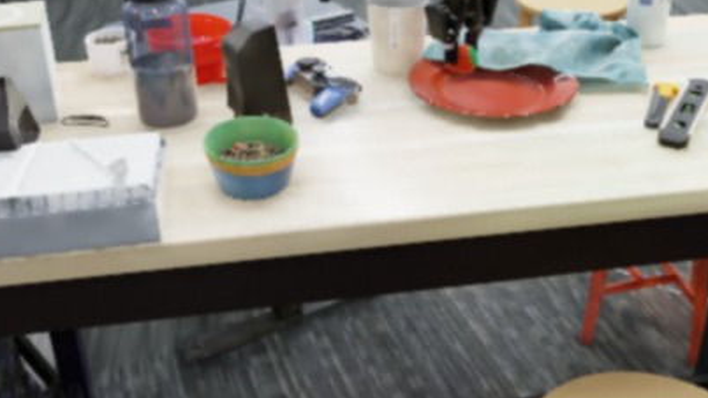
(1) distance from the tall white cup near (393, 55) to the black speaker near (247, 87)?
Solution: 30 centimetres
(2) Guess how far the teal towel near (612, 58) is from the lens.
Solution: 138 centimetres
(3) What is the distance between the camera and point (243, 353)?
Solution: 229 centimetres
